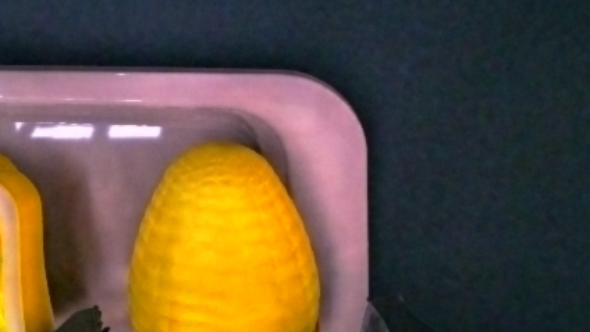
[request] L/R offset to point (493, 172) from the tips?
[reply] 5.5 cm to the right
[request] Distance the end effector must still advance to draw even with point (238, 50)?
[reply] 1.9 cm
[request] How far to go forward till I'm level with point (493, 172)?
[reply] 1.9 cm
